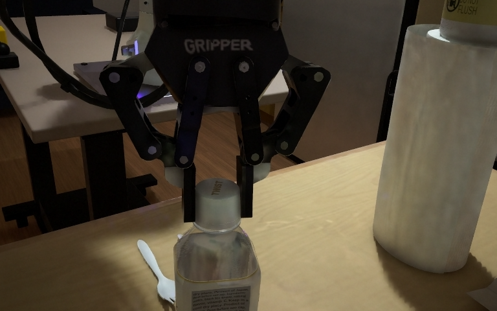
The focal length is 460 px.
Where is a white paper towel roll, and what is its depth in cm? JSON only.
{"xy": [430, 201], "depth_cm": 54.9}
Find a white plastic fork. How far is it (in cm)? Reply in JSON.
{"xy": [169, 287], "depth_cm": 53.0}
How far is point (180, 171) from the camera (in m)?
0.29
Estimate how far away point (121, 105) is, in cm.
26.1
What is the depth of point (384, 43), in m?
1.91
